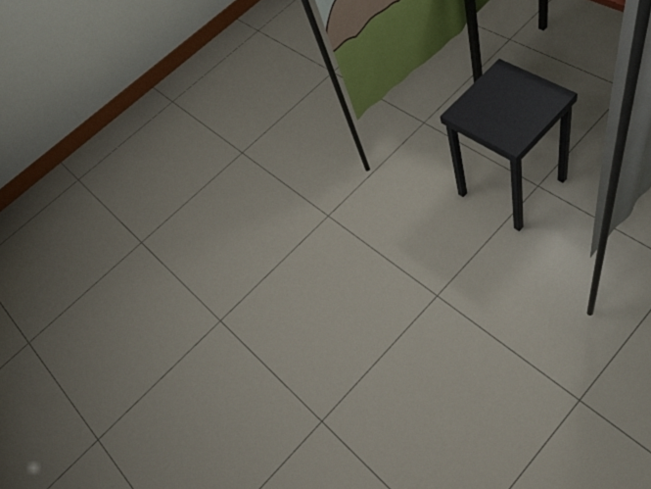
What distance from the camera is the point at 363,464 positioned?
1.952 m

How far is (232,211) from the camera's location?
105.63 inches

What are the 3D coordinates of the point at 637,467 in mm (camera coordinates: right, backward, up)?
(916, -1703, -656)

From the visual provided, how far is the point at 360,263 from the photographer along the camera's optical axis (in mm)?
2353

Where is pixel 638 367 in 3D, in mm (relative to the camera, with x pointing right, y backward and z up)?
(993, -1844, -392)

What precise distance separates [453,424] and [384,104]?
1484 mm

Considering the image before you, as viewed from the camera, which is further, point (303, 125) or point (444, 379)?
point (303, 125)

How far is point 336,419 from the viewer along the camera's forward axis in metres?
2.056

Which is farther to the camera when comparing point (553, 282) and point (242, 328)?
point (242, 328)

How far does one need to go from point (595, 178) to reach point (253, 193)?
1423 millimetres

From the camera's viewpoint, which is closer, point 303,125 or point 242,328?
point 242,328

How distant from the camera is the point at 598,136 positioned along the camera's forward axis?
7.661 feet

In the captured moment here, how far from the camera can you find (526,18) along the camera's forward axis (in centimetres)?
279.1

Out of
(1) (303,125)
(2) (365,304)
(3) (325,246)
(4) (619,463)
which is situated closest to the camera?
(4) (619,463)

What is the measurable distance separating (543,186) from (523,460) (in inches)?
40.76

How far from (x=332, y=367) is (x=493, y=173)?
0.997 m

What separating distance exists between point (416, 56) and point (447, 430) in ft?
4.538

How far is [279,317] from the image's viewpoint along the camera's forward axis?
7.650 feet

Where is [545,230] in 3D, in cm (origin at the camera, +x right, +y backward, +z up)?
(81.6, -219.0, 5.1)

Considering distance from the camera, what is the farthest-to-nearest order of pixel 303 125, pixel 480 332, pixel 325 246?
pixel 303 125 → pixel 325 246 → pixel 480 332

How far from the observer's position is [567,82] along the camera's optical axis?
8.272 feet

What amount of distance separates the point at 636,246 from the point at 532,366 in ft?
1.919

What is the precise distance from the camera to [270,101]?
2984 mm
